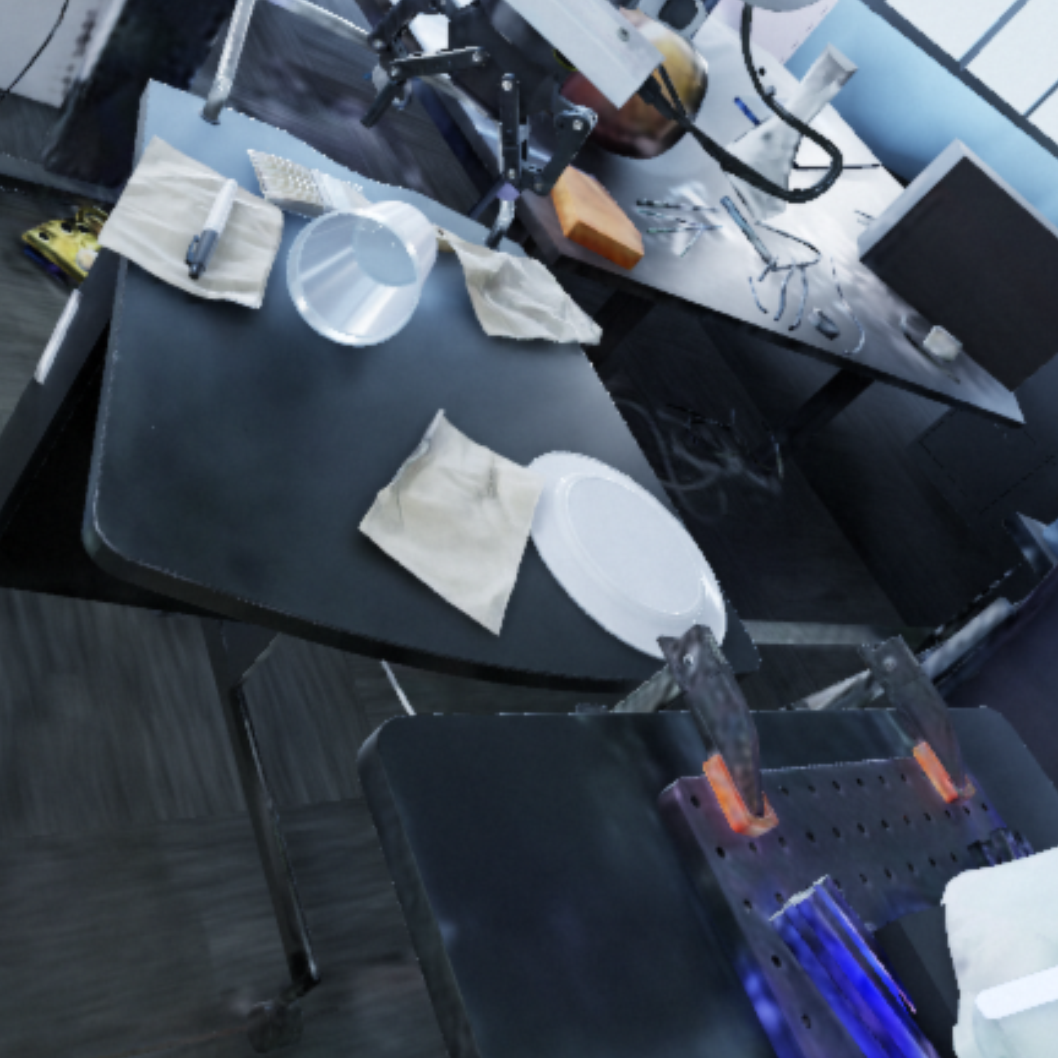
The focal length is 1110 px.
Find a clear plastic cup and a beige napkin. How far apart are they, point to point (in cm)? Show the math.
Clear plastic cup: at (378, 253), depth ≈ 85.0 cm
Beige napkin: at (444, 517), depth ≈ 70.4 cm
Offset in the image plane ≈ 20.4 cm
Depth offset = 85.0 - 70.4 = 14.6 cm
Distance = √(offset in the image plane² + depth offset²) = √(20.4² + 14.6²) = 25.1 cm
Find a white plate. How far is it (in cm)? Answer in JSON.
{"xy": [625, 591], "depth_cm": 75.8}
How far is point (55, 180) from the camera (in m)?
1.891
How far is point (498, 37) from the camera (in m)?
0.693
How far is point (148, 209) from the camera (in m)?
0.733
